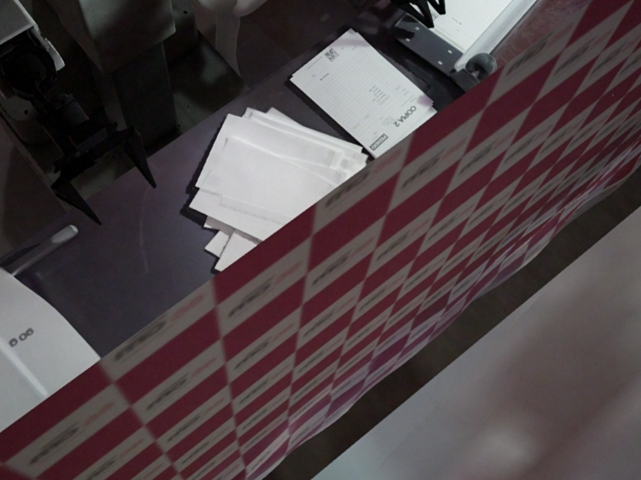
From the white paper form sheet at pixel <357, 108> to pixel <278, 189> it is 20 cm.
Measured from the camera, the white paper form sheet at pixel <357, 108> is 149 cm away.
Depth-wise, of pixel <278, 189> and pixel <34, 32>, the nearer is pixel <34, 32>.
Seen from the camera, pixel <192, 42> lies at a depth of 215 cm.
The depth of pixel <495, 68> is 148 cm.
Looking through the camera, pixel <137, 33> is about 165 cm away.
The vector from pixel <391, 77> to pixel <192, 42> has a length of 78 cm.
